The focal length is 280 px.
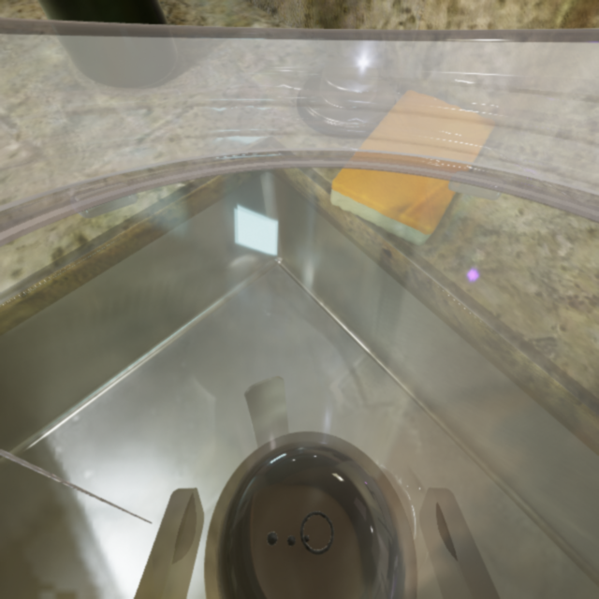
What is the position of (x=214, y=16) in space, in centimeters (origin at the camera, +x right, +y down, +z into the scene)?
(-8.8, -29.4, 29.4)

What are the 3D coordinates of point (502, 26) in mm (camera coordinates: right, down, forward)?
(121, -164, 170)

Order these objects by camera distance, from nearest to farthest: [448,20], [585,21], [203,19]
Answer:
1. [585,21]
2. [448,20]
3. [203,19]

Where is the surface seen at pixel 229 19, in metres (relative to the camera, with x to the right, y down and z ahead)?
(-0.072, -0.289, 0.291)

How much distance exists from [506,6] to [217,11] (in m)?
0.279

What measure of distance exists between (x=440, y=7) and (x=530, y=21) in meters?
0.058

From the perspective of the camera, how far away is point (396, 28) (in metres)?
0.213

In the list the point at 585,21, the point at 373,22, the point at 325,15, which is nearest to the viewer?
the point at 585,21

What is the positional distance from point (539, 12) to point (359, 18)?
0.131 meters

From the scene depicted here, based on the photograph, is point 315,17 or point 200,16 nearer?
point 315,17

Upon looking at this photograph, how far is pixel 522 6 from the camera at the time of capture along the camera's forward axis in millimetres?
158

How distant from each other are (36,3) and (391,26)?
38.1 centimetres

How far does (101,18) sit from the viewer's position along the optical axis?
20.1cm

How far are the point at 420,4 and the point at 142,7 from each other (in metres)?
0.200

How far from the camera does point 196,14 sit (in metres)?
0.295

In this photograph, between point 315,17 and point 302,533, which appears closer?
point 302,533

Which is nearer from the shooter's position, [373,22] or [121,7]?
[121,7]

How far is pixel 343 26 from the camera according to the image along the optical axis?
24.4 cm

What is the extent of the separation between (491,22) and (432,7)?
0.042 m

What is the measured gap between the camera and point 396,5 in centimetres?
20.4

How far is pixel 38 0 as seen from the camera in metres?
0.208

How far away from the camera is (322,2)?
244 millimetres

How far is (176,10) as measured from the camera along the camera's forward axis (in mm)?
298
